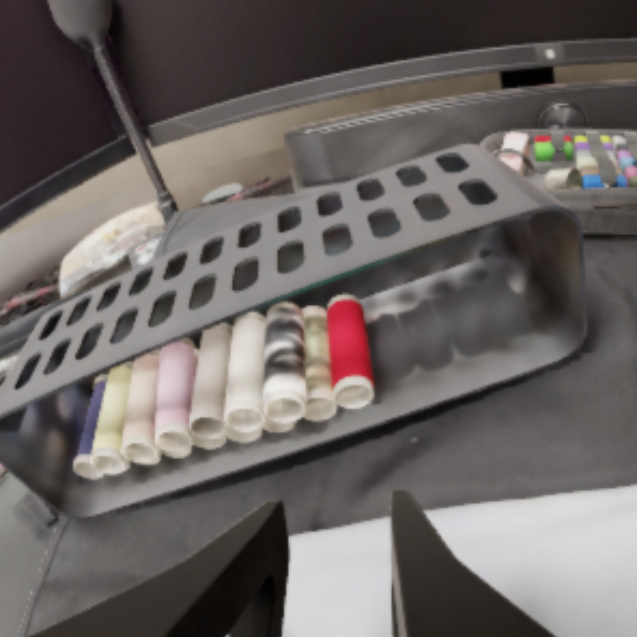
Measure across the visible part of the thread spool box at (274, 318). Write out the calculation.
Physical size ≈ 10.4 cm
Opposite edges: (241, 221), (318, 445)
Size in pixels = sqrt((318 - 241)^2 + (445 - 221)^2) = 237 px
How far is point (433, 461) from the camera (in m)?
0.224
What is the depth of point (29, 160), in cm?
34.0
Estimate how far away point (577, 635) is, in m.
0.136
